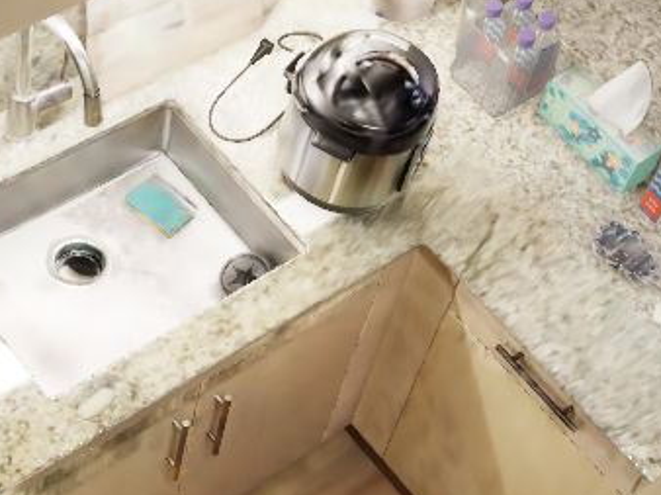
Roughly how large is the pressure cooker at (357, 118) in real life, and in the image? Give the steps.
Actual span ≈ 30.8 cm
Endpoints: (355, 212), (360, 29)
Span in the image = √((360 - 355)² + (212 - 29)²) = 183 px
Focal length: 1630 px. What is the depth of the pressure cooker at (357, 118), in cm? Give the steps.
Depth = focal length · actual span / span in the image = 1630 · 30.8 / 183 = 274.3 cm
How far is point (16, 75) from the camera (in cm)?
265.4
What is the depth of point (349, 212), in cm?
278.8
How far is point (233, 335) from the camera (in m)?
2.627
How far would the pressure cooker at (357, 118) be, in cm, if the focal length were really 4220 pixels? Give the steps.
Depth = focal length · actual span / span in the image = 4220 · 30.8 / 183 = 710.3 cm
